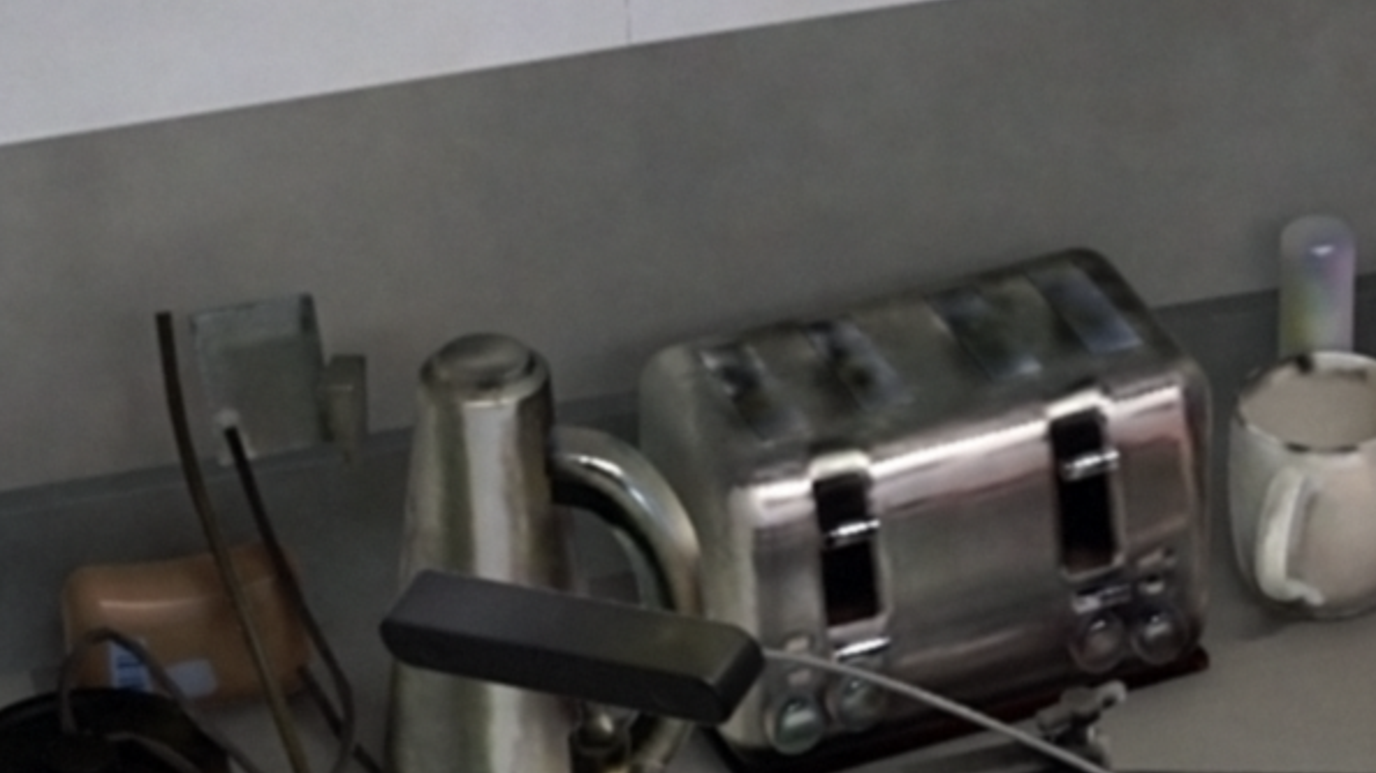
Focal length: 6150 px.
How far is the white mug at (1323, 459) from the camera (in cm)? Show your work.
Real size ≈ 13.9 cm
Edge pixels: (1323, 351), (1323, 617)
Apparent size = 617 - 351 = 266 px
Depth = focal length · real size / apparent size = 6150 · 13.9 / 266 = 321.4 cm
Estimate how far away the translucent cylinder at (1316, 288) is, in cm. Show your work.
Real size ≈ 7.0 cm
Edge pixels: (1315, 351), (1318, 215)
Apparent size = √((1318 - 1315)² + (351 - 215)²) = 136 px
Depth = focal length · real size / apparent size = 6150 · 7.0 / 136 = 316.5 cm
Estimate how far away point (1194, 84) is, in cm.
318.1
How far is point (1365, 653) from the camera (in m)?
3.172
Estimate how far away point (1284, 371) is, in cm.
319.0
